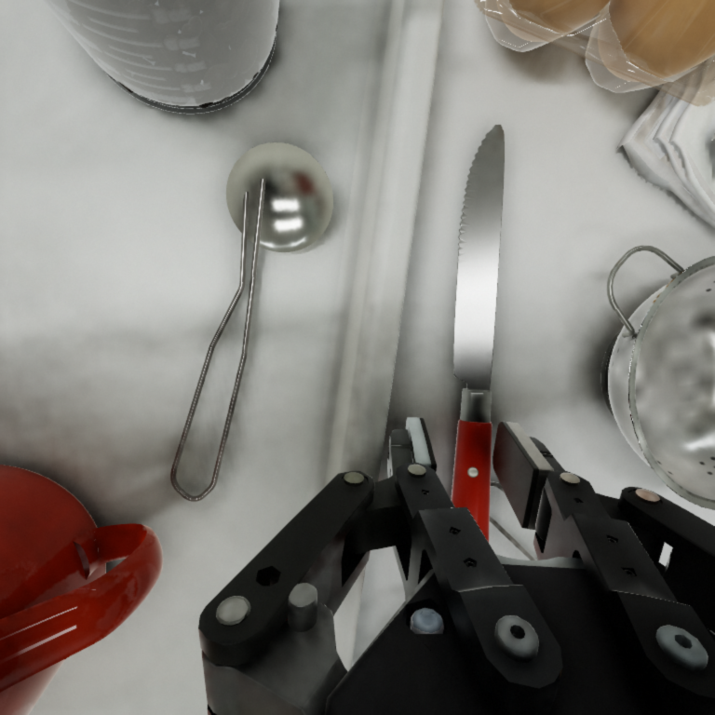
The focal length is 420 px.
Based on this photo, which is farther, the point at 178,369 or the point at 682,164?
the point at 682,164

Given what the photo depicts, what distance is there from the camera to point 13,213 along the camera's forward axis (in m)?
0.147

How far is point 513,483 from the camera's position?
146 mm

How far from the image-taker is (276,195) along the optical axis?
15.8cm

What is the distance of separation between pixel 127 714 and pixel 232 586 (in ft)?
0.454

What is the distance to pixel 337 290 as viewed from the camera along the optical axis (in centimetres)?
16.7

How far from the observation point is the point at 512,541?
0.619ft

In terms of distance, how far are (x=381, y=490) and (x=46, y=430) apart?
0.406 feet

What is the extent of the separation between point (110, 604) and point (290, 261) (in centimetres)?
12.0

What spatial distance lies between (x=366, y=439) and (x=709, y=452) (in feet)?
0.520

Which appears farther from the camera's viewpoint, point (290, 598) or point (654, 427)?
point (654, 427)

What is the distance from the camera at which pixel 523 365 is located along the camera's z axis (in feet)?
0.617

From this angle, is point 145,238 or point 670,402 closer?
point 145,238

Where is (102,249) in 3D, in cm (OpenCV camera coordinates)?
(-9.2, -3.9, 15.2)

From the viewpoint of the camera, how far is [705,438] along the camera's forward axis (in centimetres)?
19.1

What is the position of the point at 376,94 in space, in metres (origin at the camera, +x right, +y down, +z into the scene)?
(0.007, -0.102, 0.164)

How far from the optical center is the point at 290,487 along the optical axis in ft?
0.551
